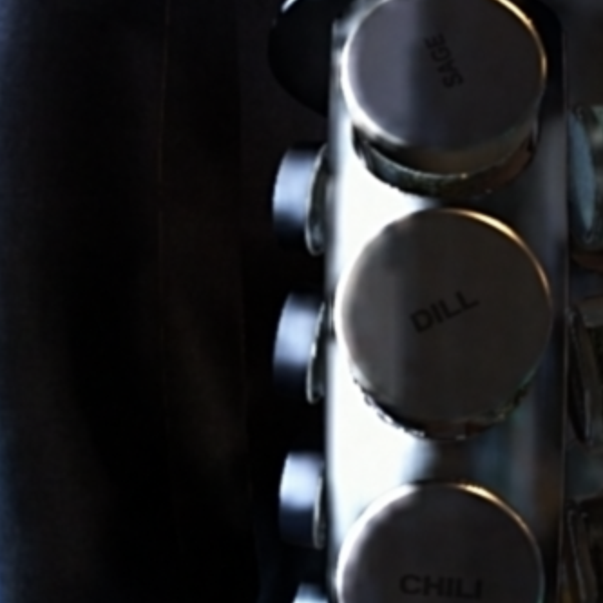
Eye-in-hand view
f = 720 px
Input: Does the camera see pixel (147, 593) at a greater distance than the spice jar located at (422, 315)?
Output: Yes.
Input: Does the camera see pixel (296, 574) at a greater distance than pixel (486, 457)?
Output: Yes.
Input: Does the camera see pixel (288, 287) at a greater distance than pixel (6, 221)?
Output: Yes.
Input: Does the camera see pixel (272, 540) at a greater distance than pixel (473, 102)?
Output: Yes.
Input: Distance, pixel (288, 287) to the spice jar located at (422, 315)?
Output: It's about 0.27 m.
